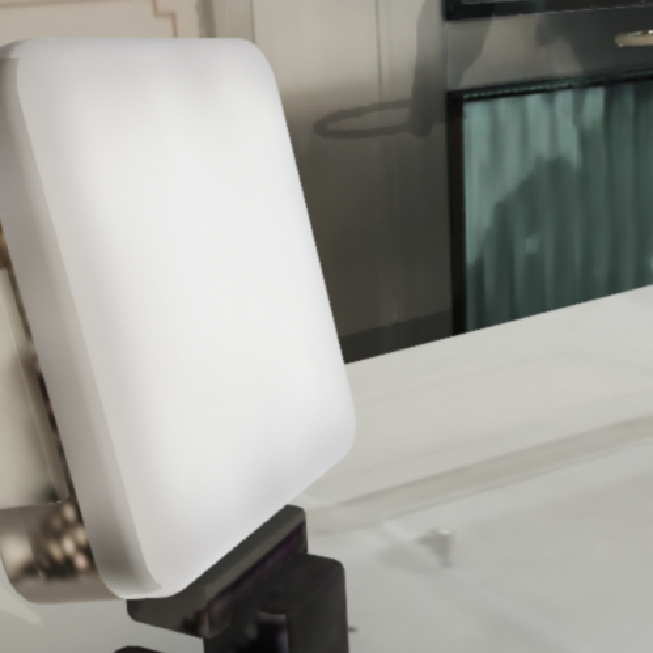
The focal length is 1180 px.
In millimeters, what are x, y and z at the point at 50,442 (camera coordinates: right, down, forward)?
(-34, 14, 143)

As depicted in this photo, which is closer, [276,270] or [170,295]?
[170,295]

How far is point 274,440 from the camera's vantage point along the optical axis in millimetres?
174

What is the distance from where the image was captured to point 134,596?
0.148 m

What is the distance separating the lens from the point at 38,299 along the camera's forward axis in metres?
0.140

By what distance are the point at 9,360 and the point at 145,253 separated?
2.3cm

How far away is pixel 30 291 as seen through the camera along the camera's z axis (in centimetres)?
14.1

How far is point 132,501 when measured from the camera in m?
0.143

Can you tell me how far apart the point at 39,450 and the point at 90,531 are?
0.012 m

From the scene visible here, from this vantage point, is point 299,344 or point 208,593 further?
point 299,344

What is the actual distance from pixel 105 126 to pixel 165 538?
0.171 feet

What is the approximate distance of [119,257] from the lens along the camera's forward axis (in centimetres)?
14.6

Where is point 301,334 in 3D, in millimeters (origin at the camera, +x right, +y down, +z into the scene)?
(-4, 1, 188)

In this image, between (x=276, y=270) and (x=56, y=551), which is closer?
(x=56, y=551)

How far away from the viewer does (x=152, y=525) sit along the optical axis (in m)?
0.144

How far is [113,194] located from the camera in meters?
0.147

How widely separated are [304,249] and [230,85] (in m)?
0.030
